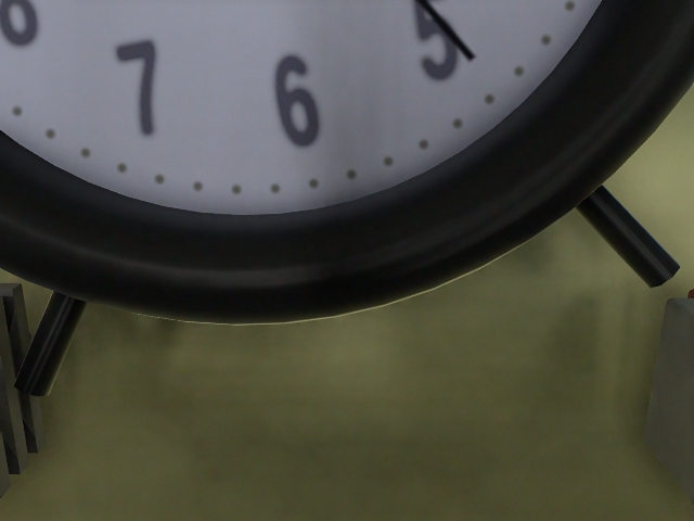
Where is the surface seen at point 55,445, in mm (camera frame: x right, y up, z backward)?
(-42, -27, -91)

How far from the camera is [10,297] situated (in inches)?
2.67

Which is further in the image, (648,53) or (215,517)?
(215,517)

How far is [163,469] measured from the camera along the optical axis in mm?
92

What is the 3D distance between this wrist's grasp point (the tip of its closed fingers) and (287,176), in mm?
26

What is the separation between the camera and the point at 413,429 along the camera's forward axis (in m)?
0.091

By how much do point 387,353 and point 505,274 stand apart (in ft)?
0.065

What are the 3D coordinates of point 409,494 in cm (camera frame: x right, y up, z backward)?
(0.9, -3.4, -9.2)

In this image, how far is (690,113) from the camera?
8.5 centimetres

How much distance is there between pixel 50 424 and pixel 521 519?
0.227ft

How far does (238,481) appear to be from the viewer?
0.301ft

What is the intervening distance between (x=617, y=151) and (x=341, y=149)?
0.073 ft

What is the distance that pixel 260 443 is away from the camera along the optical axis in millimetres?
91

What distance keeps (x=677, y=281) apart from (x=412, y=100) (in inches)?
2.15

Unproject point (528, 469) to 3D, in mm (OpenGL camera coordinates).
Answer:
(26, -30, -91)

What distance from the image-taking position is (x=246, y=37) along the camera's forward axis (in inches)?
2.14

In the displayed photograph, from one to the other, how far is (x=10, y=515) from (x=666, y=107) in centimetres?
9.9

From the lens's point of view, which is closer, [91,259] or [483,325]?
[91,259]

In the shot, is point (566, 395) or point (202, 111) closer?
point (202, 111)

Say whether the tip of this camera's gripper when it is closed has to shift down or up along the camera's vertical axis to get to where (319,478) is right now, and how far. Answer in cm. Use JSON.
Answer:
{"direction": "down", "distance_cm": 1.9}

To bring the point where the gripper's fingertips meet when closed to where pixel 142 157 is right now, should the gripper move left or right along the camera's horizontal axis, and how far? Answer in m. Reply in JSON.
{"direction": "left", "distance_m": 0.017}

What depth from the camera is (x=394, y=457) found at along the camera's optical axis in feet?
0.299

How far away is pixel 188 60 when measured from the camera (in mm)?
55

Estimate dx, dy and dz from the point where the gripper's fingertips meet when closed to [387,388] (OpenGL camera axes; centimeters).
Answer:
(0.6, -0.6, -1.7)

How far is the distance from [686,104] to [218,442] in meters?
0.080
